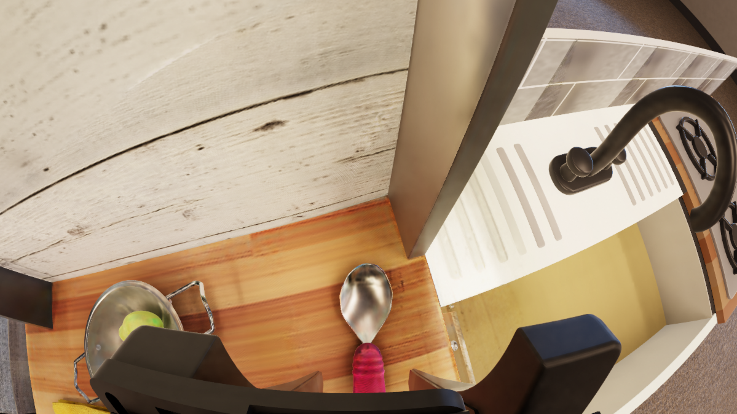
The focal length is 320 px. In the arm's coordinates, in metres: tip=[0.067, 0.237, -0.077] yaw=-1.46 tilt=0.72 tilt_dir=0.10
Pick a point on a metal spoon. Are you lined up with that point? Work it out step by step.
Metal spoon: at (366, 283)
Going straight down, the gripper lands at: (365, 371)
Gap right in the picture ≈ 0.002 m
Gap up in the picture ≈ 0.053 m
Picture right, in the arm's axes = (cos(yaw), sin(yaw)) = (cos(-1.46), sin(-1.46)) = (0.111, -0.994)
Picture up, in the arm's axes = (-sin(yaw), cos(yaw)) = (0.994, 0.111)
Move = gap right × picture right + gap up × picture up = 0.002 × (0.111, -0.994) + 0.053 × (0.994, 0.111) = (0.053, 0.004) m
Goal = tip + move = (0.067, 0.237) + (0.053, 0.004) = (0.120, 0.241) m
Distance to move = √(0.053² + 0.004²) = 0.053 m
Lined up (within 0.02 m)? 0.053 ≥ 0.02, so no
